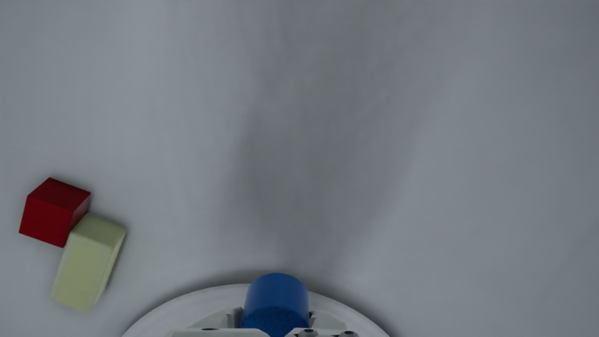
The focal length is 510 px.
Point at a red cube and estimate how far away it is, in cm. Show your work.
Location: (62, 206)
Edges: (43, 241), (64, 182)
Apparent span = sqrt((64 - 43)^2 + (241 - 182)^2) = 63 px
Actual span ≈ 2.8 cm
Distance = focal length * actual span / apparent span = 510 * 2.8 / 63 = 22.7 cm
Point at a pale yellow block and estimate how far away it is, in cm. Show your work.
Location: (71, 282)
Edges: (69, 307), (103, 218)
Apparent span = sqrt((103 - 69)^2 + (307 - 218)^2) = 95 px
Actual span ≈ 4.4 cm
Distance = focal length * actual span / apparent span = 510 * 4.4 / 95 = 23.6 cm
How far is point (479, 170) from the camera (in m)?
0.230
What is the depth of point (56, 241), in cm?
22.5
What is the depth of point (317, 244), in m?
0.246
